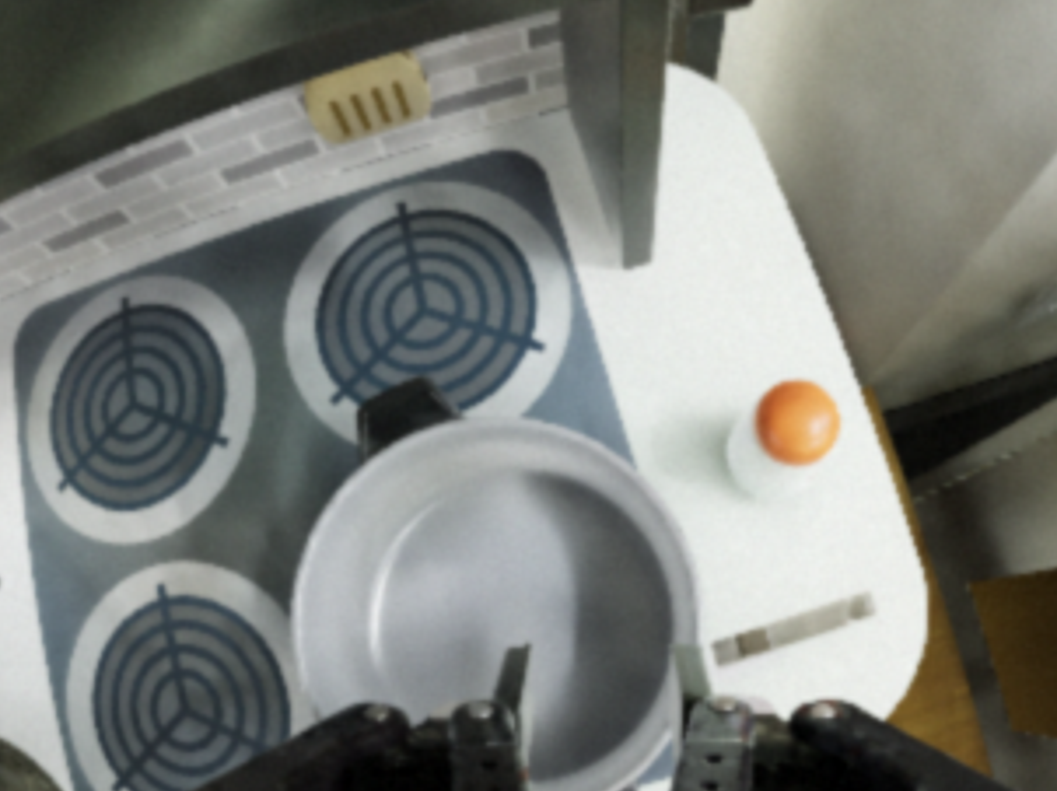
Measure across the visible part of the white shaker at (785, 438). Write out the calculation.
True span ≈ 3.0 cm
Edge pixels: (749, 409), (822, 468)
Span in the image = √((822 − 749)² + (468 − 409)²) = 94 px
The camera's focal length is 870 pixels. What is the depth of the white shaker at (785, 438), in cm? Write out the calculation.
Distance from the camera = focal length × true span ÷ span in the image = 870 × 3.0 ÷ 94 = 27.8 cm
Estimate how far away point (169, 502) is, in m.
0.319
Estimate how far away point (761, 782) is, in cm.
15.5
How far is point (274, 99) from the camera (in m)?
0.296
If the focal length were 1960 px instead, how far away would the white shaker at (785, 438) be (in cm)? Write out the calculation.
Distance from the camera = focal length × true span ÷ span in the image = 1960 × 3.0 ÷ 94 = 62.6 cm
